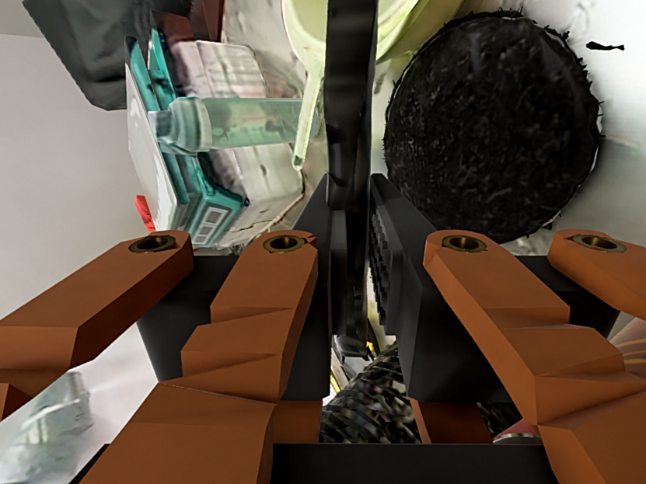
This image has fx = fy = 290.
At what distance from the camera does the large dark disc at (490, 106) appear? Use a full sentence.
The distance between the lens and the large dark disc at (490, 106) is 0.256m.

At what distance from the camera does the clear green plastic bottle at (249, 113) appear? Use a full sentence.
The distance between the lens and the clear green plastic bottle at (249, 113) is 0.423m.

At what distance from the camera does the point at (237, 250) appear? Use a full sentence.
The distance between the lens and the point at (237, 250) is 1.036m.

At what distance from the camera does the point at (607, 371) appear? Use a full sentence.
The distance between the lens and the point at (607, 371) is 0.022m.

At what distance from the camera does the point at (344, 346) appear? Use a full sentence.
The distance between the lens and the point at (344, 346) is 0.108m.

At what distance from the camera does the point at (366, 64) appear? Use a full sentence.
The distance between the lens and the point at (366, 64) is 0.069m.

